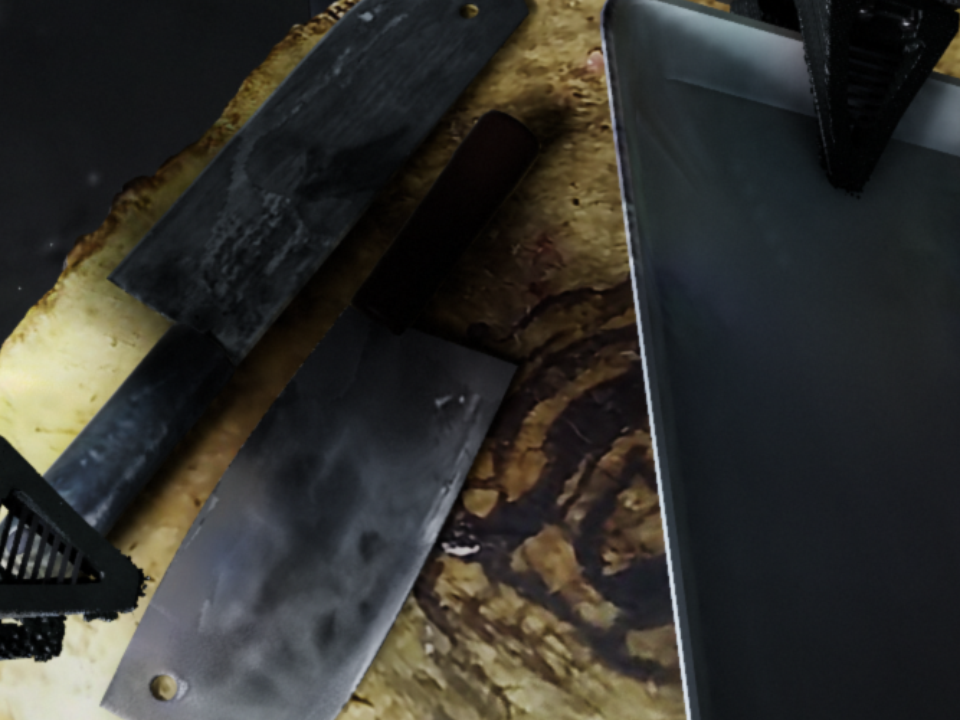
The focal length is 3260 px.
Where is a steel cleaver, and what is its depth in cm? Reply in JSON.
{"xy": [245, 678], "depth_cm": 144.0}
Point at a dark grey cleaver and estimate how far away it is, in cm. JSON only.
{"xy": [406, 69], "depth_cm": 154.3}
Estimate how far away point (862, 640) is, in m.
1.14
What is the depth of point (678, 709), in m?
1.42
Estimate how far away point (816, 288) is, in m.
1.21
